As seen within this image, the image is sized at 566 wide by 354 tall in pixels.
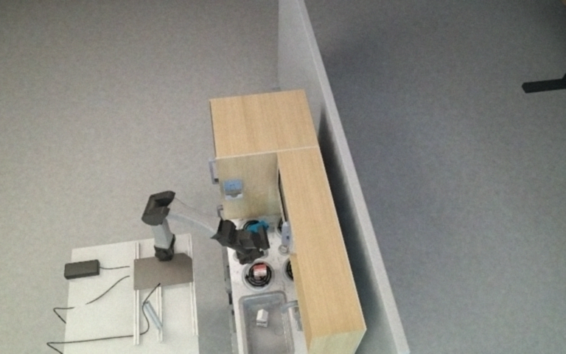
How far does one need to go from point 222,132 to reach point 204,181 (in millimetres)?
1186

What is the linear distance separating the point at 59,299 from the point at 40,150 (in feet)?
3.395

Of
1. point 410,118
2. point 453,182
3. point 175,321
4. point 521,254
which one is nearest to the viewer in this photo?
point 175,321

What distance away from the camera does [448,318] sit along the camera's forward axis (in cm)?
255.5

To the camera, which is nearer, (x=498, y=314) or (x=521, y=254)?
(x=498, y=314)

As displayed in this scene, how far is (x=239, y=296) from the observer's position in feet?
6.470

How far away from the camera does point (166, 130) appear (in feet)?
10.593

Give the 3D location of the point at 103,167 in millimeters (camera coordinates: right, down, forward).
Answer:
(-1106, -57, 3053)

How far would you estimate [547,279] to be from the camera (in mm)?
2688

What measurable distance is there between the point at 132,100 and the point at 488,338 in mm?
2612

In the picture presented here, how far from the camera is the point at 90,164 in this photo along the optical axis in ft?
10.051

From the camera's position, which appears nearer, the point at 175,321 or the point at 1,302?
the point at 175,321

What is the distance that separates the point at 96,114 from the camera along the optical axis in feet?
10.814

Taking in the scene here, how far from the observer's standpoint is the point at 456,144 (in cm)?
321.2

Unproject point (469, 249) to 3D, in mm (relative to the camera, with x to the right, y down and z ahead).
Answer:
(1050, 408, 2783)

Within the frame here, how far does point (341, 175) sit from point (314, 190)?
205 mm

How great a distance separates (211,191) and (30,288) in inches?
42.92

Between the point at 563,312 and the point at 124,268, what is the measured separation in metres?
2.212

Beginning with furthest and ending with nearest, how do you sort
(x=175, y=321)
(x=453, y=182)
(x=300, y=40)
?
(x=453, y=182) → (x=300, y=40) → (x=175, y=321)

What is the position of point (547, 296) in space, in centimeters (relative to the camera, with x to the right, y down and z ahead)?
(140.9, 63.7, 263.4)

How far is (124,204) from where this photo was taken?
290.6 cm

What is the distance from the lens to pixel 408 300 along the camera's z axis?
2607mm

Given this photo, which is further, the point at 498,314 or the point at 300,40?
the point at 498,314
